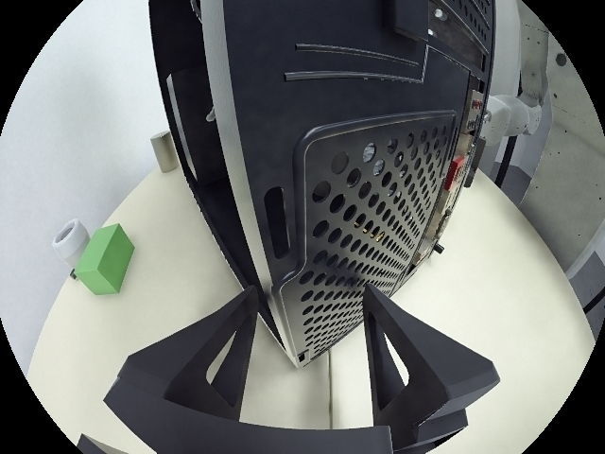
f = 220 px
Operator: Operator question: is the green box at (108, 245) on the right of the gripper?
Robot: no
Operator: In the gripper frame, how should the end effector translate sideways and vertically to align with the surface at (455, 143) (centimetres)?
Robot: right by 7.7, then up by 8.1
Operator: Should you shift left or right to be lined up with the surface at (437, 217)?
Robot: right
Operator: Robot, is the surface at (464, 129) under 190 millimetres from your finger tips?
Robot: yes
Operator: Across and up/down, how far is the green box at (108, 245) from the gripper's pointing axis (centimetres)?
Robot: left by 23.8, then down by 2.1
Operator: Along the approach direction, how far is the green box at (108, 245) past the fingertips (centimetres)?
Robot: 6.0
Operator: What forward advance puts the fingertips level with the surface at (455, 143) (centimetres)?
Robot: 2.3
